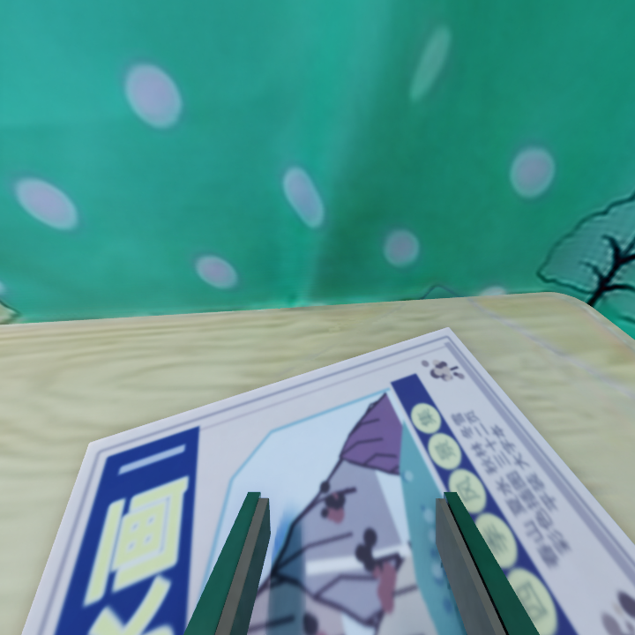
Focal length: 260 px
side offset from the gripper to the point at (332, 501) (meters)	left: 0.007
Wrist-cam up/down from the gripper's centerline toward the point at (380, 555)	down
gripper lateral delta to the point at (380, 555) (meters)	right: 0.011
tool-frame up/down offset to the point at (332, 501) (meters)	down: 0.017
